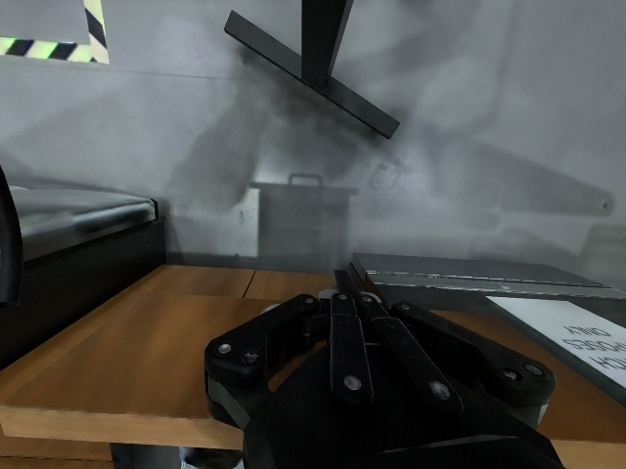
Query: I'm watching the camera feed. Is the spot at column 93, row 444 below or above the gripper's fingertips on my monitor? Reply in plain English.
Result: In the shot, the spot at column 93, row 444 is below the gripper's fingertips.
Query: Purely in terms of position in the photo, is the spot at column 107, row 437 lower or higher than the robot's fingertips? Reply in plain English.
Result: In the photo, the spot at column 107, row 437 appears lower than the robot's fingertips.
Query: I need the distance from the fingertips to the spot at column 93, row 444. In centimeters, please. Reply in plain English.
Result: I'd put it at 40.3 cm.
